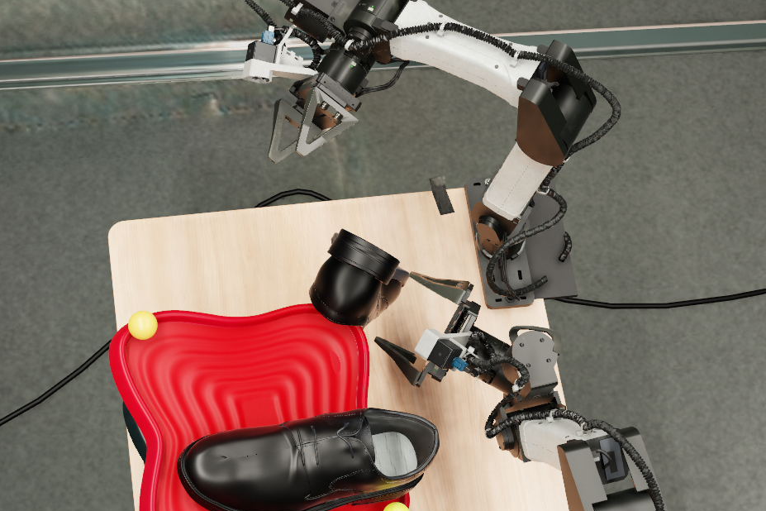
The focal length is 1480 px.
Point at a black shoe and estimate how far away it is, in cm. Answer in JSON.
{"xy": [354, 466], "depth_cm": 153.1}
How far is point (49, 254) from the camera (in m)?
2.78
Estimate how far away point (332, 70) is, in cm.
182.9
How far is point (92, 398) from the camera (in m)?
2.69
